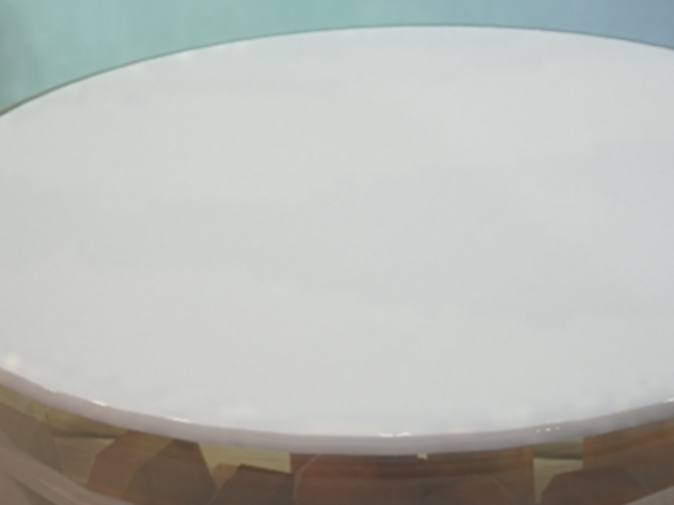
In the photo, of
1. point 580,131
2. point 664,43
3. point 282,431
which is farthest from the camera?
point 664,43

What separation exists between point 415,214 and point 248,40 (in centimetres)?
3.4

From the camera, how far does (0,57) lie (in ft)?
1.586

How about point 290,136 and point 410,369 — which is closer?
point 410,369

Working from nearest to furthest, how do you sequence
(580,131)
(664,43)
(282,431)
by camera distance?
1. (282,431)
2. (580,131)
3. (664,43)

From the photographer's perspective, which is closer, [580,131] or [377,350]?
[377,350]

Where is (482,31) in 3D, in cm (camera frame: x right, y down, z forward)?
(1.1, -1.7, 8.2)

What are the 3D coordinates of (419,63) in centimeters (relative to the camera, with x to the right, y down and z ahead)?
(0.6, -1.3, 7.6)

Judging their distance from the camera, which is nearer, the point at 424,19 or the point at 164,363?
the point at 164,363

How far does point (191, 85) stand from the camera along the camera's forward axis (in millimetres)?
74

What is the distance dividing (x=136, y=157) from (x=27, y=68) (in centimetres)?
44.5

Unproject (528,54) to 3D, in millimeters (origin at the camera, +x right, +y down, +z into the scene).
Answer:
(13, -14, 76)

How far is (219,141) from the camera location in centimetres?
6.4

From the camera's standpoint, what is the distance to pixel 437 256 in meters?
0.050

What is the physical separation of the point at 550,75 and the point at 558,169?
0.052ft

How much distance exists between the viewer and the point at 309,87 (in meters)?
0.072

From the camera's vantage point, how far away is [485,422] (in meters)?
0.038

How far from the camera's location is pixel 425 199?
5.5 centimetres

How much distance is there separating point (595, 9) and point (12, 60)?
0.813 feet

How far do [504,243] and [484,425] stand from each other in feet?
0.047

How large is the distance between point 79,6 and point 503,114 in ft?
1.403

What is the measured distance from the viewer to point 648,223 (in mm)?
52

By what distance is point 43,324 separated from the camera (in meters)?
0.046
